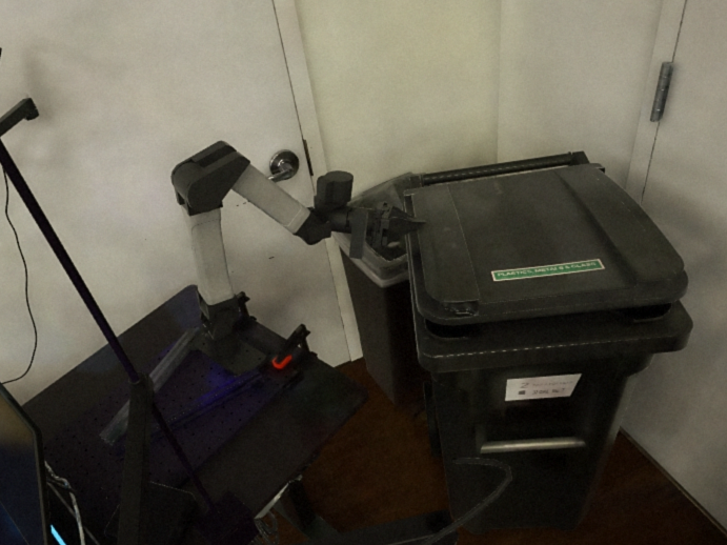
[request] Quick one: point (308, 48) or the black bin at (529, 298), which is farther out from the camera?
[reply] Point (308, 48).
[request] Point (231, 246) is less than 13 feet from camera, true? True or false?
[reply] True.
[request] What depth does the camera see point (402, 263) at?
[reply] 4.9 feet.
